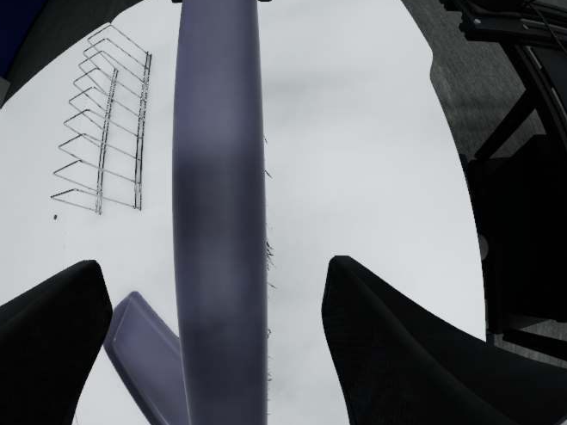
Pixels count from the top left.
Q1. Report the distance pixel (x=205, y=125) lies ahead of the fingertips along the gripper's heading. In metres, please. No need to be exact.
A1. About 0.01 m.

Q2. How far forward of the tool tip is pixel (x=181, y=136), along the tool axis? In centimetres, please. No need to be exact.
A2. Estimated 1 cm.

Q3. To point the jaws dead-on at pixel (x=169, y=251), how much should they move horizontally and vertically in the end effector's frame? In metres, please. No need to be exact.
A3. It's 0.08 m to the left and 0.12 m down.

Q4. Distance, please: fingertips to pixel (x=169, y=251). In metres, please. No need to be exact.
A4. approx 0.27 m

